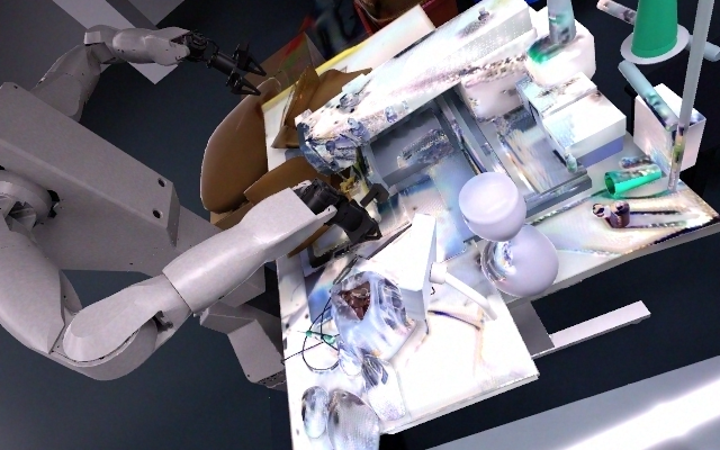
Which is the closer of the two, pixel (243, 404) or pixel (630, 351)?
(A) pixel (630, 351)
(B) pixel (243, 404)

(A)

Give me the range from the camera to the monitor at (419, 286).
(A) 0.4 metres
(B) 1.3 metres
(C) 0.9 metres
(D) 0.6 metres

(D)

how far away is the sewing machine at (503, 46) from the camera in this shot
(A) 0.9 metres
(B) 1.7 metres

(A)

